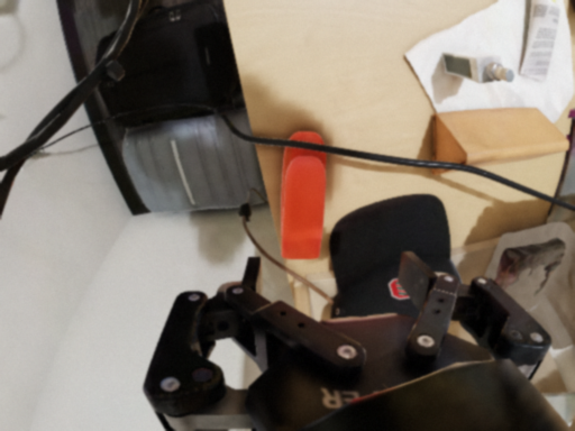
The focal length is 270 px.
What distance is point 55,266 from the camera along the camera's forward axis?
61.1 centimetres

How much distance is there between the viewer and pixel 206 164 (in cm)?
83.1

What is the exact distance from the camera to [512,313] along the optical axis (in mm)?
77

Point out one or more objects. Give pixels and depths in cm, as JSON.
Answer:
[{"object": "brown triangular case", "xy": [490, 135], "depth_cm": 19.0}, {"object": "small white bottle", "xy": [462, 64], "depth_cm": 16.6}, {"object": "white tube", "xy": [539, 71], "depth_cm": 17.4}, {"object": "black cable", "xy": [439, 165], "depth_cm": 19.4}]

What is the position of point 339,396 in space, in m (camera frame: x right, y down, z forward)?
(0.014, 0.048, 0.058)

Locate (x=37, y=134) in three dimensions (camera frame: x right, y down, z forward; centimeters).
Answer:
(-9.5, -3.1, 6.6)

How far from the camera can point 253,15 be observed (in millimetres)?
177

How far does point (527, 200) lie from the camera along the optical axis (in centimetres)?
28.9

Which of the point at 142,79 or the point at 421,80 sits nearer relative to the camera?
the point at 421,80

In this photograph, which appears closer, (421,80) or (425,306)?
(425,306)

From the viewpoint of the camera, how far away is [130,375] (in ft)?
1.568

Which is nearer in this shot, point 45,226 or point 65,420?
point 65,420

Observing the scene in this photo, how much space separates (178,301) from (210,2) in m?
0.783

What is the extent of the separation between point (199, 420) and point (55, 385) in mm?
831

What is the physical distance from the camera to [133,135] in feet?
2.630

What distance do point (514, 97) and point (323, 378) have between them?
33.7 centimetres

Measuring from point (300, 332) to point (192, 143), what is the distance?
0.826 m

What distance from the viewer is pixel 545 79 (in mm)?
179
